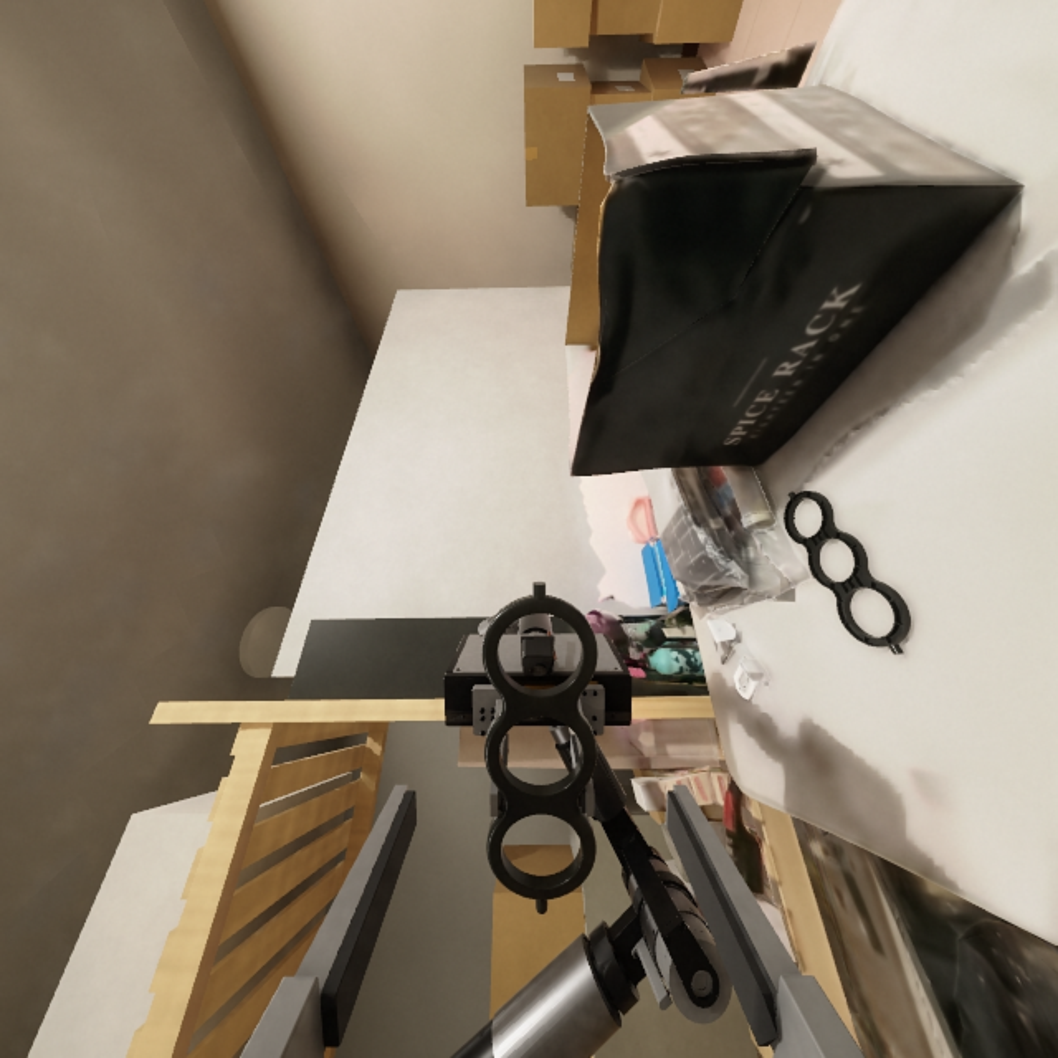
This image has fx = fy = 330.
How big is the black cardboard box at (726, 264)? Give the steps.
True size ≈ 40.2 cm
Edge pixels: (585, 132), (847, 376)
Size in the image = √((847 - 585)² + (376 - 132)²) = 358 px
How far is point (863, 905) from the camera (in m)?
0.708
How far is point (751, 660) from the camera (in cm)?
45.7
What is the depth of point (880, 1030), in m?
0.667
